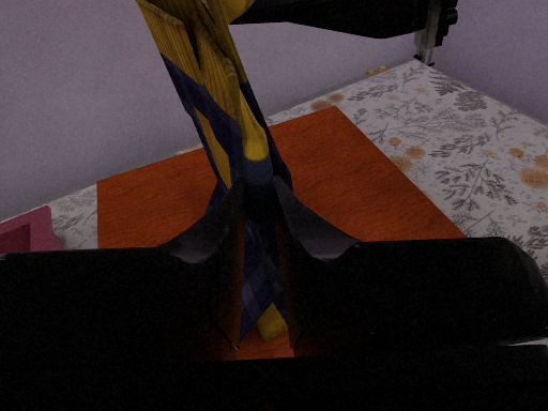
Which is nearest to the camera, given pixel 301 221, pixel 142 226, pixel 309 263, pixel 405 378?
pixel 405 378

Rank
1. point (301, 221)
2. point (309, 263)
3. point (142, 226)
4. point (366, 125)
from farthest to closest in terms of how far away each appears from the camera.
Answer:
point (366, 125), point (142, 226), point (301, 221), point (309, 263)

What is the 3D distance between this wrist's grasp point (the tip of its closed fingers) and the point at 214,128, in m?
0.059

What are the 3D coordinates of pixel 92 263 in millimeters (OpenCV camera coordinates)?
(-19, 6, 35)

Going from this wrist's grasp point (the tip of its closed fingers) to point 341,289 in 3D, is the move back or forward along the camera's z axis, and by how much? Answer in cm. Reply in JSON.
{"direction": "back", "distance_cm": 10.0}

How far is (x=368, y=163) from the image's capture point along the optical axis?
41.3 cm

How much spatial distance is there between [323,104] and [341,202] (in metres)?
0.328

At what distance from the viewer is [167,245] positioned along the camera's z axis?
0.251 feet

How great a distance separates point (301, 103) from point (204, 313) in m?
0.654

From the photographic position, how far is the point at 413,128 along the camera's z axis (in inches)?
22.10

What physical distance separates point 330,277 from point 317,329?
0.067ft

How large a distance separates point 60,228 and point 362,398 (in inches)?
22.39

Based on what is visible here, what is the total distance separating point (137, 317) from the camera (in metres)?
0.032

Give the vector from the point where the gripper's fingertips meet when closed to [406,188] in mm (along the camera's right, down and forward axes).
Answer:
(159, -4, 236)

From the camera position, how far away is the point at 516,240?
40.1 centimetres

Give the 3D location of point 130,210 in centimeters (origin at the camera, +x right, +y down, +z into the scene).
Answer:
(-17.5, 0.6, 40.2)

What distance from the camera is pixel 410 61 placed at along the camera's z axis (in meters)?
0.713

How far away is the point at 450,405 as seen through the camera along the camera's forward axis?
30 mm

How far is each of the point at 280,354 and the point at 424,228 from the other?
0.192 m

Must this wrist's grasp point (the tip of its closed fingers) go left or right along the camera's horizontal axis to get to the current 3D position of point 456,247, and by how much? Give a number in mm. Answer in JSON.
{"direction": "right", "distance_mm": 27}

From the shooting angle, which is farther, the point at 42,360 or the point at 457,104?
the point at 457,104

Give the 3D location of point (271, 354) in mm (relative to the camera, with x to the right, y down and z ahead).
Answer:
(-2, 124, 274)

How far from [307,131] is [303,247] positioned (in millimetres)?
414

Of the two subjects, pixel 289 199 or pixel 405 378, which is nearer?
pixel 405 378

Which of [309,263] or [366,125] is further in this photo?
[366,125]

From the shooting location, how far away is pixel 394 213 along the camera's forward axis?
1.170ft

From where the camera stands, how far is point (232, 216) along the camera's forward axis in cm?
10.0
